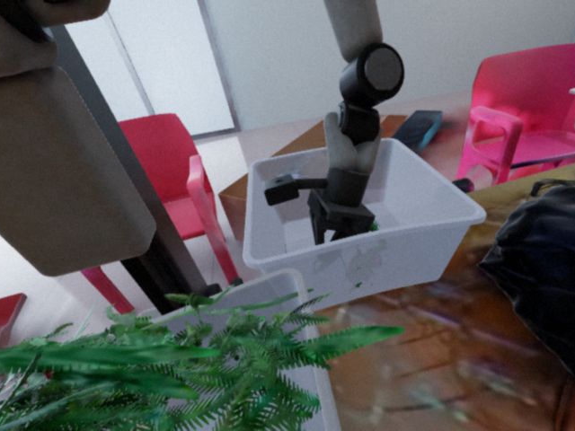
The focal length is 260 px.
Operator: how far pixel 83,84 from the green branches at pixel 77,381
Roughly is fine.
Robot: 47cm
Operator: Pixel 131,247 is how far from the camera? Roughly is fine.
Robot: 45cm
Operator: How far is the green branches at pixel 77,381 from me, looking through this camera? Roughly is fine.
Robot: 19cm
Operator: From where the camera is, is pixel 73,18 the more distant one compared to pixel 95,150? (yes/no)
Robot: no
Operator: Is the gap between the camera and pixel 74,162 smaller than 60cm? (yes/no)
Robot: yes
